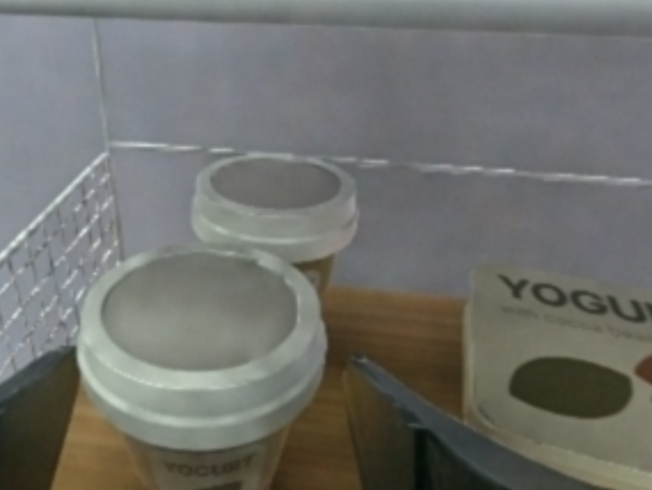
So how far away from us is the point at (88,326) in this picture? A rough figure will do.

Roughly 11 cm.

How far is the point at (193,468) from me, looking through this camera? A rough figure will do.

Roughly 12 cm.

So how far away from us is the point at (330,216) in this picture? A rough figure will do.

Roughly 18 cm.

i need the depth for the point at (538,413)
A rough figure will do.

Roughly 16 cm.

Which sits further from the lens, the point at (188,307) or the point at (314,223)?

The point at (314,223).

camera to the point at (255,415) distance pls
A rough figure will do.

Roughly 11 cm.

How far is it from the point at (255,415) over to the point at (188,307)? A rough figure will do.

Roughly 3 cm.

